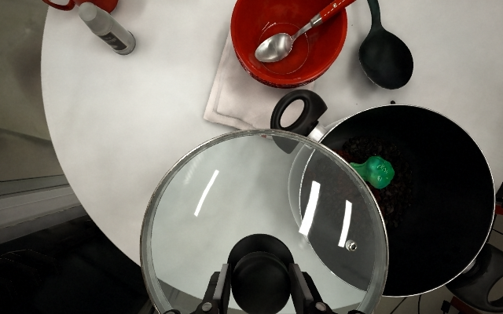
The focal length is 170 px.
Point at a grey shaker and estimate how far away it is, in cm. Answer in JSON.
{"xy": [90, 14], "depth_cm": 24.5}
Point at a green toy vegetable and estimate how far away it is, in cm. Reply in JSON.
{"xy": [380, 172], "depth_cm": 25.8}
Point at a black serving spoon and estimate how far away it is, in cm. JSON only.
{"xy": [395, 65], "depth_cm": 29.4}
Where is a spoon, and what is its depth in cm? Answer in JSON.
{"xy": [268, 49], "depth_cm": 29.1}
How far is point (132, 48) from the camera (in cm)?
31.2
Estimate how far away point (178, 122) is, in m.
0.318
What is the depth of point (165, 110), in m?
0.317
